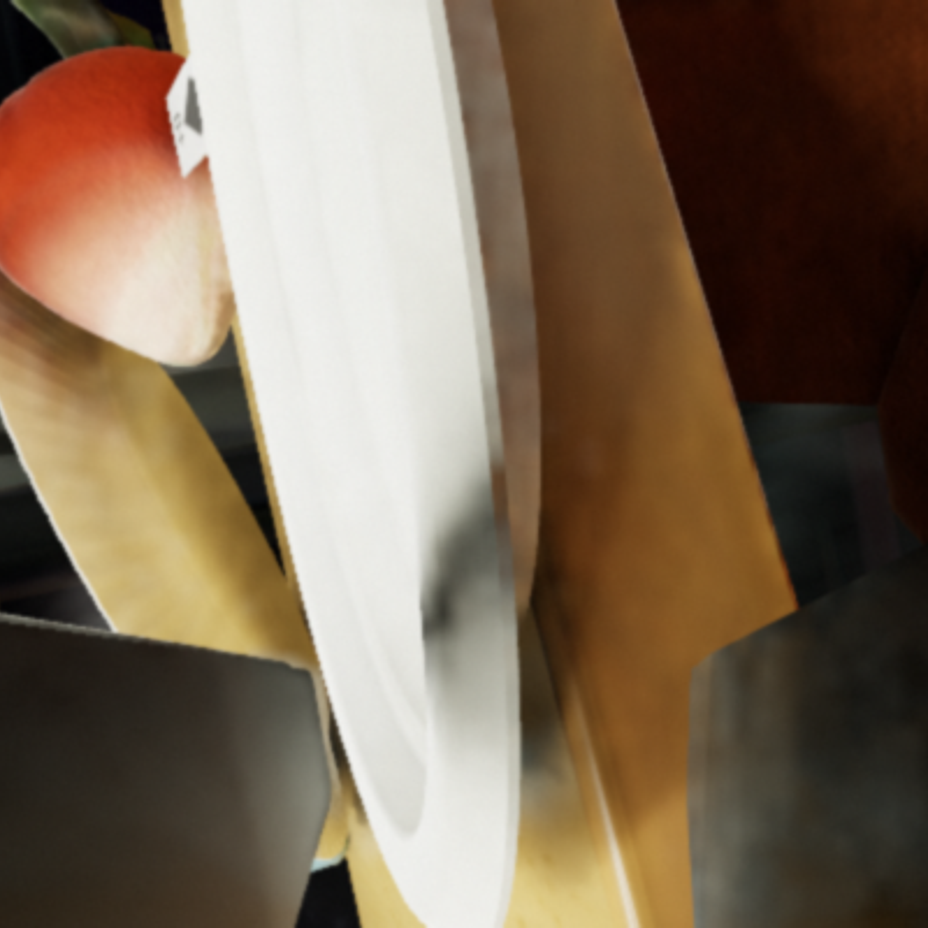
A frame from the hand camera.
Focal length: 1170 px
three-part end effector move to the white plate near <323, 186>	left by 1.6 in; up by 0.0 in; forward by 4.9 in
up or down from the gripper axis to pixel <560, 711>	down
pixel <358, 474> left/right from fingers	left by 1.4 in
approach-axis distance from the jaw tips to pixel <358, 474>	4.2 in
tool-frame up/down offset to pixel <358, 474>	down by 1.7 in
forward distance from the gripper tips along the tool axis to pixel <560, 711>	1.2 in
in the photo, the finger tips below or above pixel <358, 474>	below
